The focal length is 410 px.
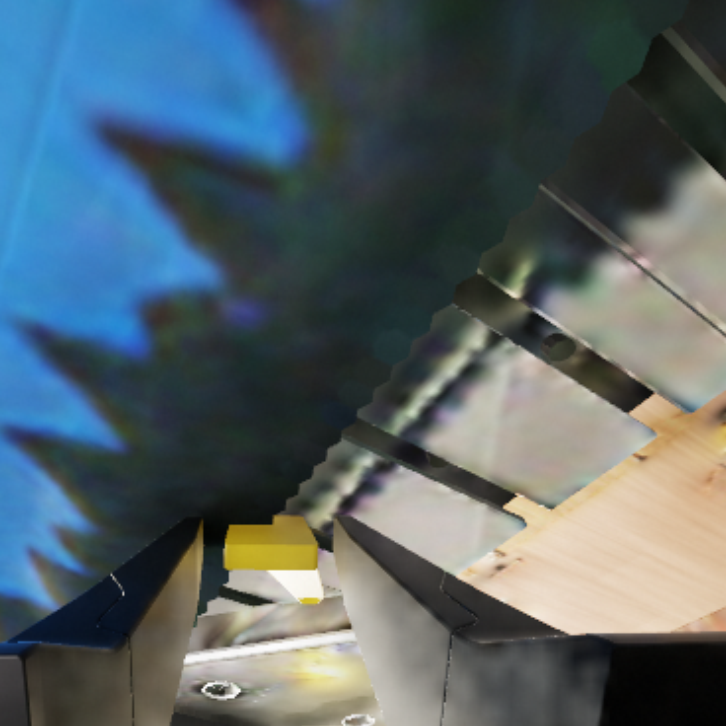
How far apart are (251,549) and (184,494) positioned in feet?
0.074

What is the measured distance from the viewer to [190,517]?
91 mm

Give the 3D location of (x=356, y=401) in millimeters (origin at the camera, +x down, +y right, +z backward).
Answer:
(9, -4, -87)

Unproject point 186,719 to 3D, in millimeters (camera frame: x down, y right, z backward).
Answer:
(133, -67, -132)

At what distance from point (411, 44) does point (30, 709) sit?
82 mm

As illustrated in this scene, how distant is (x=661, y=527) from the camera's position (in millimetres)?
1577

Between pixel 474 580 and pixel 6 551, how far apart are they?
1.720 metres

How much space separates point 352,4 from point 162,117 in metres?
0.029

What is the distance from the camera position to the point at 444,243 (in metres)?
0.073

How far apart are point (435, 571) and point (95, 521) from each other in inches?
3.08

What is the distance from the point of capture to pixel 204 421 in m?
0.080

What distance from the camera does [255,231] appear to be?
6.7 cm

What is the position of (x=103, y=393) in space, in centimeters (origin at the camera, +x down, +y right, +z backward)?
(0.7, -5.6, -7.5)

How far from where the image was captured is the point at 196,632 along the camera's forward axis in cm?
12.6

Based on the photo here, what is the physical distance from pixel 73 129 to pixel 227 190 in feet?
0.083

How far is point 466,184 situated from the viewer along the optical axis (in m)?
0.069

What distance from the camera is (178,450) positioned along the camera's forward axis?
0.082 m

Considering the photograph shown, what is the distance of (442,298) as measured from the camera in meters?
0.079
